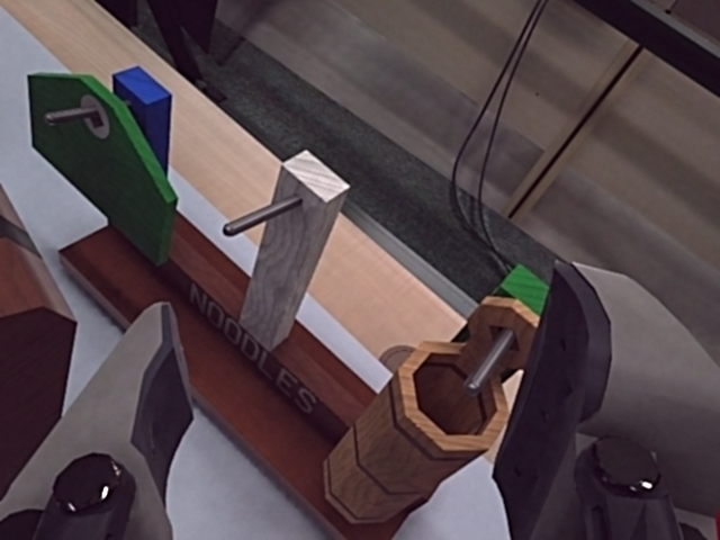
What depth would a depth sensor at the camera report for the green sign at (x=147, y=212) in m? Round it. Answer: 0.28
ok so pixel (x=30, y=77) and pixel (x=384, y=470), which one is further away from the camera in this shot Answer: pixel (x=30, y=77)
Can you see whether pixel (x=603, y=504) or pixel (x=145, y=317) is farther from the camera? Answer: pixel (x=145, y=317)
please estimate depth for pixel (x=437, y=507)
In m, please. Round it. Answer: 0.35
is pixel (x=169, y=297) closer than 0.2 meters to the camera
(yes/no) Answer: no
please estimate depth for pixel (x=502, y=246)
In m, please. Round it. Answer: 1.49
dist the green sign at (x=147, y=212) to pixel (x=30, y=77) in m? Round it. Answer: 0.09
